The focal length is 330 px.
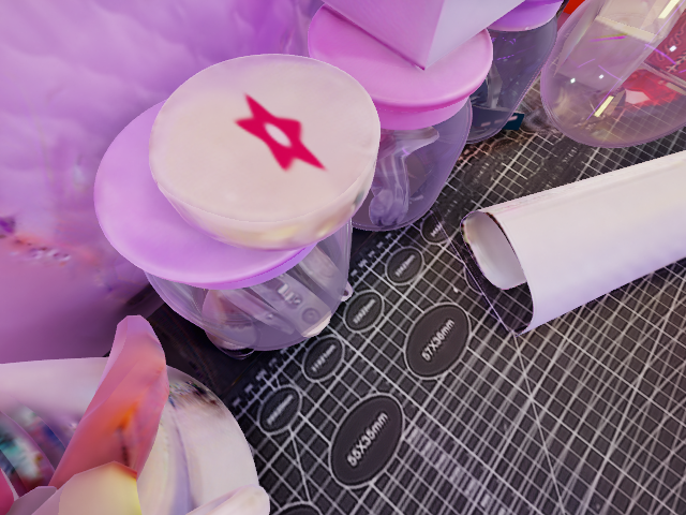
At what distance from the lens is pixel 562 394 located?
0.207m

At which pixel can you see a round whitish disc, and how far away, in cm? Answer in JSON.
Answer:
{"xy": [233, 175], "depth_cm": 9.9}

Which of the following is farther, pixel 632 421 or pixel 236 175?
pixel 632 421

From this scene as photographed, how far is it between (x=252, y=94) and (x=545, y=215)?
0.591 feet

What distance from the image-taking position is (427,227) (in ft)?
0.817

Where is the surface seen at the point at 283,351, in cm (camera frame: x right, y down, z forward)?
(-3.8, 6.0, 20.8)

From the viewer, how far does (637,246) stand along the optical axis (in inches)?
7.98

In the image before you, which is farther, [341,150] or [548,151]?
[548,151]

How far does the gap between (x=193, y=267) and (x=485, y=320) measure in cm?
19.0

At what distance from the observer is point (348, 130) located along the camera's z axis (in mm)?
108

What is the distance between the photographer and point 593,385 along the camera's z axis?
21.0cm

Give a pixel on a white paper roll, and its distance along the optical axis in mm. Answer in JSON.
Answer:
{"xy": [632, 223], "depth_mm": 203}

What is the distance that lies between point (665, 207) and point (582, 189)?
0.052m

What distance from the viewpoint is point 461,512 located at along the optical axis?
18.0 cm

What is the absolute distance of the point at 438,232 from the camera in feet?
0.814

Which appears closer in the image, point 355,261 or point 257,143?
point 257,143

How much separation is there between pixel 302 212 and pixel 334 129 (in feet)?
0.109

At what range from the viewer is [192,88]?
11.4 centimetres

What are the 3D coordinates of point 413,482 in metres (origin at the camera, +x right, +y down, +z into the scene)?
(0.039, 0.126, 0.184)
